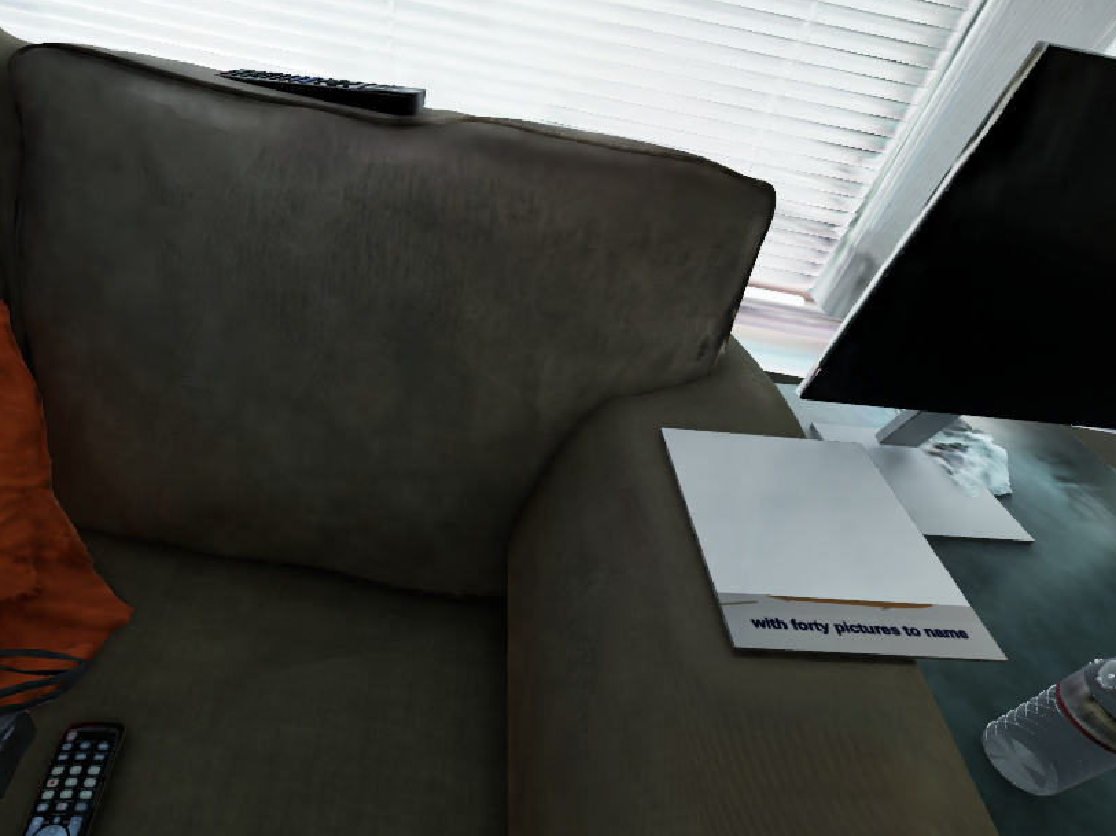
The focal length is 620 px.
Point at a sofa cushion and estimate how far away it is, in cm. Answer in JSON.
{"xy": [261, 360], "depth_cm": 58.3}
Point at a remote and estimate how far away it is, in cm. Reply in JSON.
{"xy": [72, 817], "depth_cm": 48.5}
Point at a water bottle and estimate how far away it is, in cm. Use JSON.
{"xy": [1082, 706], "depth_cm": 45.5}
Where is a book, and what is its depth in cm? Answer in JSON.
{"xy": [838, 531], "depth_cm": 49.6}
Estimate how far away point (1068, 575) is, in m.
0.716
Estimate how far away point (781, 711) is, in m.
0.381
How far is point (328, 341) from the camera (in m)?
0.570
